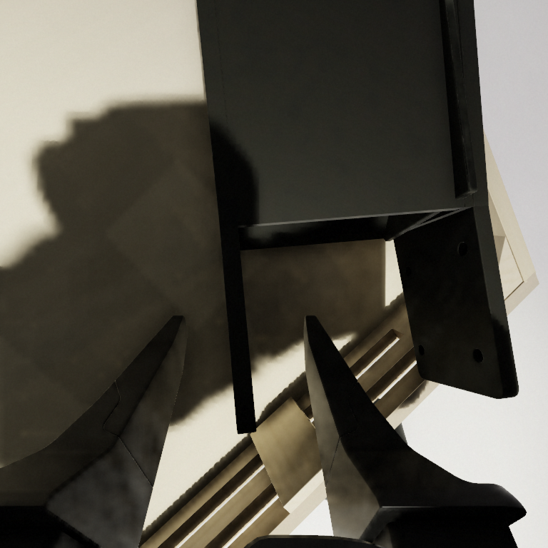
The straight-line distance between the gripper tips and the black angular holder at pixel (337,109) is 8.2 cm.
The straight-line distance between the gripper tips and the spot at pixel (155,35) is 12.0 cm.
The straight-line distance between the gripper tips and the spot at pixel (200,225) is 5.3 cm.
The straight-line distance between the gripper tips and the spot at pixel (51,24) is 13.1 cm.
